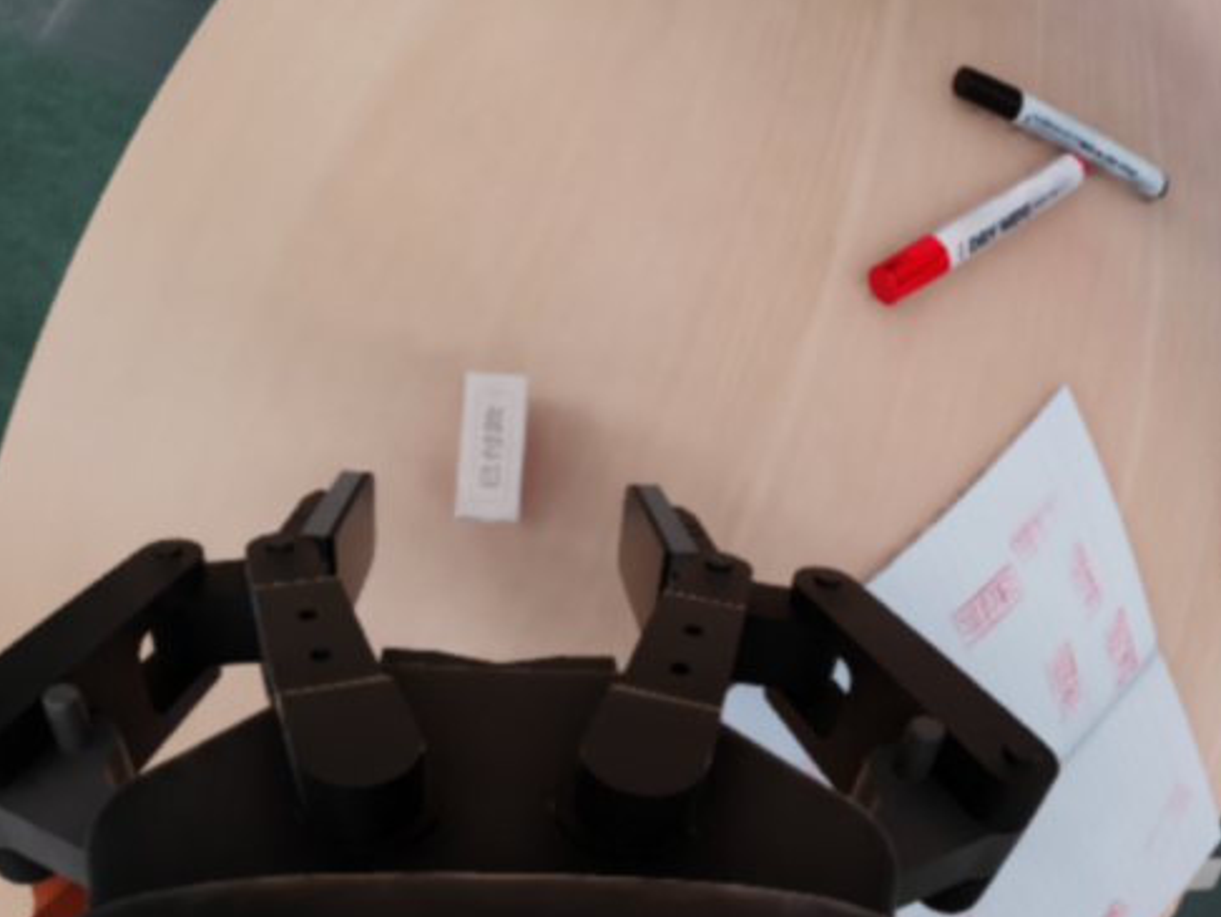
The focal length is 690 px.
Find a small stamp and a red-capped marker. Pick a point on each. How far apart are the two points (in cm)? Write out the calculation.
Small stamp: pixel (473, 498), depth ≈ 15.6 cm
Red-capped marker: pixel (1048, 189), depth ≈ 22.1 cm
Gap in the image plane ≈ 26.3 cm
Depth gap = 22.1 − 15.6 = 6.5 cm
Straight-line distance = √(gap in the image plane² + depth gap²) = √(26.3² + 6.5²) = 27.1 cm
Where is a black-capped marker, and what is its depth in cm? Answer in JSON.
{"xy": [1086, 136], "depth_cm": 22.5}
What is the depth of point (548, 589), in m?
0.222
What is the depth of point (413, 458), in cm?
22.3
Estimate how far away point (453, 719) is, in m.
0.073
